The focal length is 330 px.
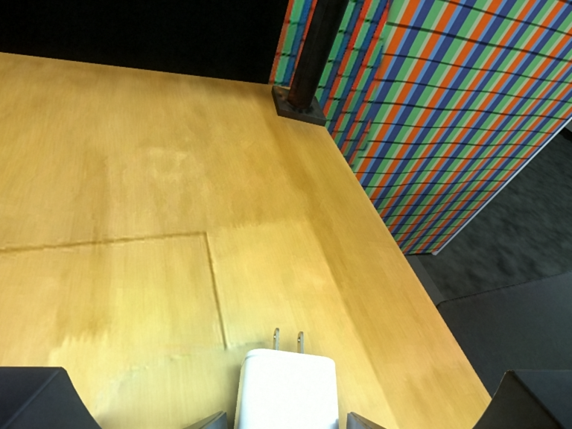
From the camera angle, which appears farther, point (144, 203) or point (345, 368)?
point (144, 203)

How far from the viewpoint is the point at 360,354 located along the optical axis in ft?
0.602

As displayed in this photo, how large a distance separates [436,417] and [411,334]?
44 mm

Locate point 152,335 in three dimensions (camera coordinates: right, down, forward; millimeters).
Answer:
(-66, 60, 162)

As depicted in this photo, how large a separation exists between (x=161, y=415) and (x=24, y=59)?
323 mm

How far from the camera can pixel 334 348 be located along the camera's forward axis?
0.182 m

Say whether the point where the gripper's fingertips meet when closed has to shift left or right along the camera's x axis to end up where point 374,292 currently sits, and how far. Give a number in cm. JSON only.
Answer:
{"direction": "right", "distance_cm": 5.8}

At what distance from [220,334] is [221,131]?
0.609 feet

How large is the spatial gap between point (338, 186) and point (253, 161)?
76mm

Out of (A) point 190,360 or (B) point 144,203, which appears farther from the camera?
(B) point 144,203

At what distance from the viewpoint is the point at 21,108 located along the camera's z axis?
0.808ft

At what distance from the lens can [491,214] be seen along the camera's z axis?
5.639ft

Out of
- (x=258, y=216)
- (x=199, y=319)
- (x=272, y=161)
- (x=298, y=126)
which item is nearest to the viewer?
(x=199, y=319)

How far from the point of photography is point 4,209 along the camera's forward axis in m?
0.187

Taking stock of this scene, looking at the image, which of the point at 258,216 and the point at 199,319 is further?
the point at 258,216

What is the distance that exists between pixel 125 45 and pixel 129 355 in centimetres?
33.4

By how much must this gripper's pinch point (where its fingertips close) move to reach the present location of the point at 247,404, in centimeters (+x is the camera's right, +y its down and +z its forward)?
(-1.6, -1.1, -0.7)

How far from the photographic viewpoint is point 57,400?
0.140ft

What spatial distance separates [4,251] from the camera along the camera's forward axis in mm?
171

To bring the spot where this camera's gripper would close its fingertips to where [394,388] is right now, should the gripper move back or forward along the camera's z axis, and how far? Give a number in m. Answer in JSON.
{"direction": "forward", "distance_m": 0.038}

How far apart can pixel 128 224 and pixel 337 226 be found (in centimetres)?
14.4

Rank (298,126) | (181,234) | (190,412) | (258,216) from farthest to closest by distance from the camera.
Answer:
1. (298,126)
2. (258,216)
3. (181,234)
4. (190,412)

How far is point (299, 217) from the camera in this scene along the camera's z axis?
0.245m

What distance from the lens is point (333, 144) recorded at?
1.073 feet

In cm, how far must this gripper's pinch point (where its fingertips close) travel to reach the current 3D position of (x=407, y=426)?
6.9

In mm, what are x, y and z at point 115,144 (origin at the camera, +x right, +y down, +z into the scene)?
(-129, -53, 246)

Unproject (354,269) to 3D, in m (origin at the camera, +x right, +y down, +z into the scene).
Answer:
(0.047, 0.038, 0.225)
